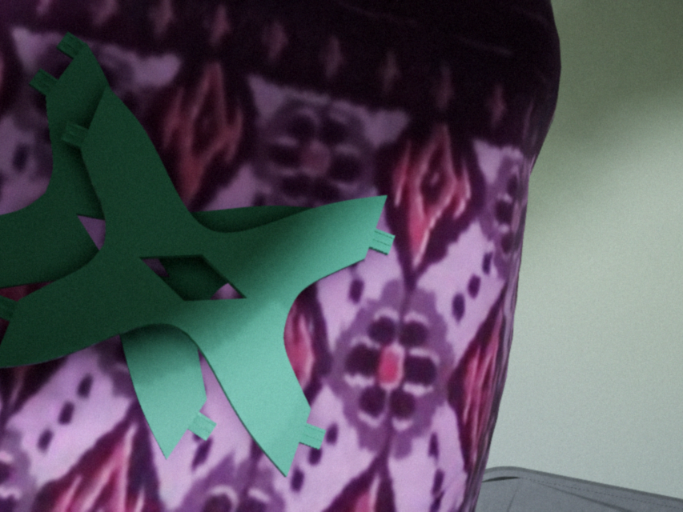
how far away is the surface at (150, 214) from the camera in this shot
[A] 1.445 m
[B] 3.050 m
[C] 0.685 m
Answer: C
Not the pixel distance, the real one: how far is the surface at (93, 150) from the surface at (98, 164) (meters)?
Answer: 0.006 m
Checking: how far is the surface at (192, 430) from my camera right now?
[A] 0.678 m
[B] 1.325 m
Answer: A
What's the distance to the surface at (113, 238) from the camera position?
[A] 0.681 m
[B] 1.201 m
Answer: A
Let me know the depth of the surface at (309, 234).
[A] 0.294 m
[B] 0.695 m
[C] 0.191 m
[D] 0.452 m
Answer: B
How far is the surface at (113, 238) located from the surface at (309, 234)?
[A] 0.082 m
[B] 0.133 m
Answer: A
